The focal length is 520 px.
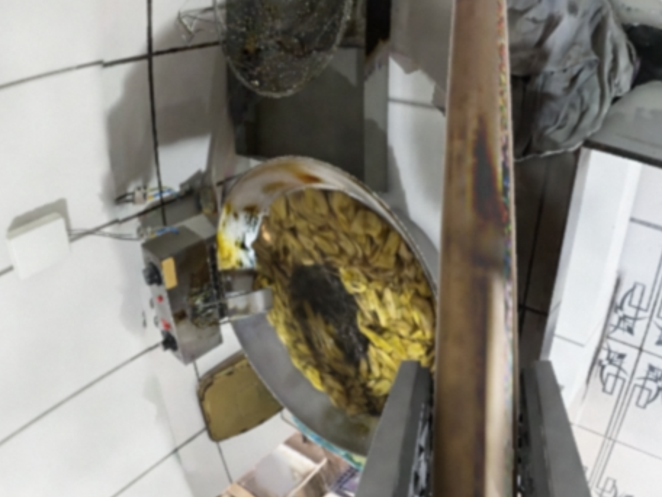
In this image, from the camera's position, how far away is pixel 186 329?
1049 mm

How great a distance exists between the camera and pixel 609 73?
0.602m

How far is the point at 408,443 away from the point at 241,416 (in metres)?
1.411

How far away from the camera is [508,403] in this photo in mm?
88

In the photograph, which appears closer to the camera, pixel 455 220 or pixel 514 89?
pixel 455 220

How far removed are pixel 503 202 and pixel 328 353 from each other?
0.935m

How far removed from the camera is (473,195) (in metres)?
0.108

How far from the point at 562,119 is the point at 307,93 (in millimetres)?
551

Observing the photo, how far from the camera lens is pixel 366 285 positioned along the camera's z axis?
87.3 cm

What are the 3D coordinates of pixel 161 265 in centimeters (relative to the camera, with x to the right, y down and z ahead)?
(-32.5, 2.4, 96.9)

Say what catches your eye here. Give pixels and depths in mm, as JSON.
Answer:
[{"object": "steel fryer control box", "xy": [167, 256], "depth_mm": 974}, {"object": "large pan", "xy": [251, 204], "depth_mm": 997}, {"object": "long wooden spatula", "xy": [475, 334], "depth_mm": 94}]

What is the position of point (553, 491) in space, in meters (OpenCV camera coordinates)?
(0.030, 0.034, 0.063)

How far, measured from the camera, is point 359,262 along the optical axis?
0.866 meters

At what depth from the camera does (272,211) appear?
0.994m

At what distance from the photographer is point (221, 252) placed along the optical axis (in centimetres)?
107.7

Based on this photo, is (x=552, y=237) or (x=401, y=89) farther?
(x=401, y=89)

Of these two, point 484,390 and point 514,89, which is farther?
point 514,89

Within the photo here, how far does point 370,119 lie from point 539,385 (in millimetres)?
855
